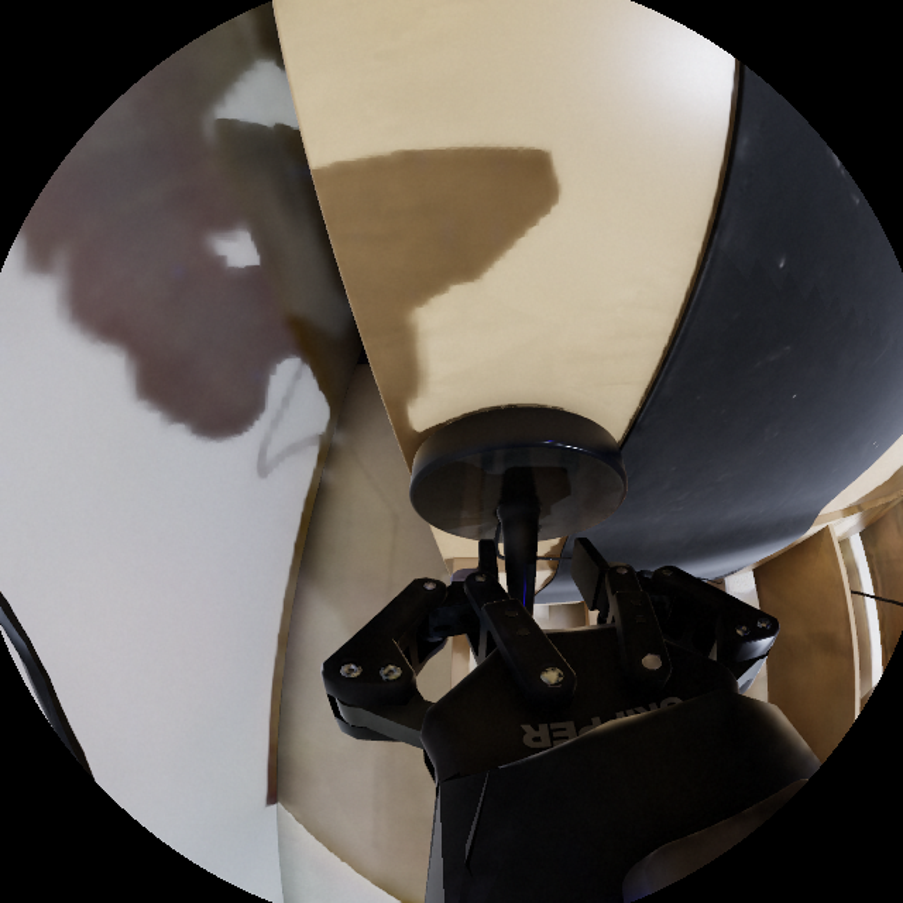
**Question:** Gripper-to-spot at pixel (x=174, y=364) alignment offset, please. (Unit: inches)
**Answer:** 15.8 inches left, then 5.5 inches up

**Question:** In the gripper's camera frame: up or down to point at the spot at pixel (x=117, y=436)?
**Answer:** Up

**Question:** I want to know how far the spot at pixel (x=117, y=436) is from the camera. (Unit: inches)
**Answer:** 9.0 inches

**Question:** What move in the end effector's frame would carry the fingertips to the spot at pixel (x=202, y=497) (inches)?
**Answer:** 15.5 inches left, then 1.6 inches down, then 7.0 inches forward

